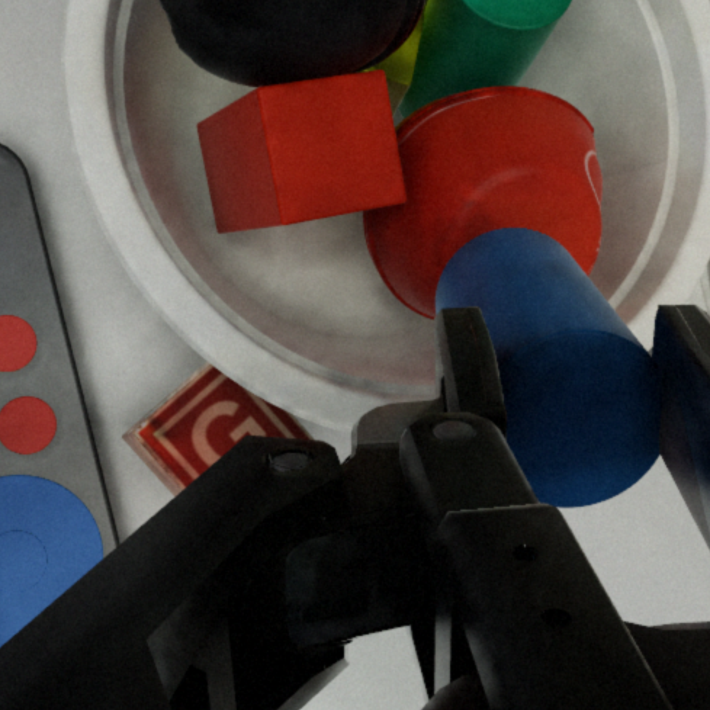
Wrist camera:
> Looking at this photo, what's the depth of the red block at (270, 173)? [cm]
22.4 cm.
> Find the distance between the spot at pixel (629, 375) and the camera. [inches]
6.4 in.
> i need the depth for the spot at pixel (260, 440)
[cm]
12.3 cm.
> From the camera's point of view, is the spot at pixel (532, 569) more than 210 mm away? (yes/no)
No.
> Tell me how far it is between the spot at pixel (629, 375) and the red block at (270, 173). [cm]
9.4 cm.
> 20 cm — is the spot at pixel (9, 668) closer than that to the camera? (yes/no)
Yes.
